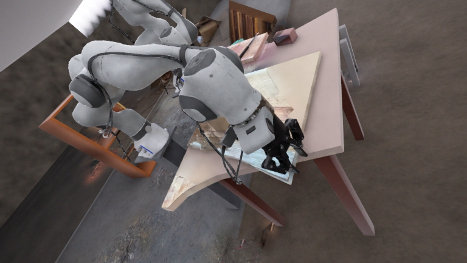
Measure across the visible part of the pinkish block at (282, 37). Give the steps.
Real size ≈ 10.3 cm
Endpoints: (273, 40), (296, 34)
Apparent size = sqrt((296 - 273)^2 + (40 - 34)^2) = 24 px
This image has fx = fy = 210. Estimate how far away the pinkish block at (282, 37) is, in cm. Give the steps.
Distance from the camera = focal length * real size / apparent size = 210 * 10.3 / 24 = 90.1 cm
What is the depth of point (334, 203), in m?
1.25
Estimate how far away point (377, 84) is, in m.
1.56
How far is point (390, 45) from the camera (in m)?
1.71
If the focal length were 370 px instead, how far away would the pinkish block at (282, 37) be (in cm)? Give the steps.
Distance from the camera = focal length * real size / apparent size = 370 * 10.3 / 24 = 158.8 cm
